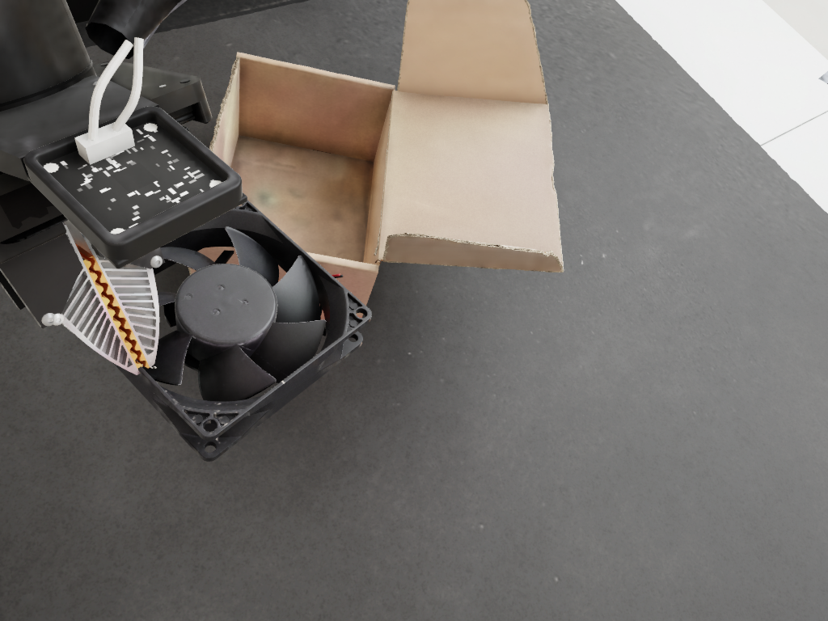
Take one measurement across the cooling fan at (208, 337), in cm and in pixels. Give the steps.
Physical span ~ 9.5 cm
Opposite edges: (140, 392), (311, 256)
Apparent span = sqrt((311 - 140)**2 + (392 - 256)**2) = 218 px
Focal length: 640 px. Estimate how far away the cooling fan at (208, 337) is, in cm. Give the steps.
Depth = focal length * physical span / apparent span = 640 * 9.5 / 218 = 27.9 cm
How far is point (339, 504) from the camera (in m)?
0.430
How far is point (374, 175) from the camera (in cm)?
54.6
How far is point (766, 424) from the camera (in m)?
0.542
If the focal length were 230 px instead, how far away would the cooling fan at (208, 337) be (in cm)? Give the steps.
Depth = focal length * physical span / apparent span = 230 * 9.5 / 218 = 10.0 cm
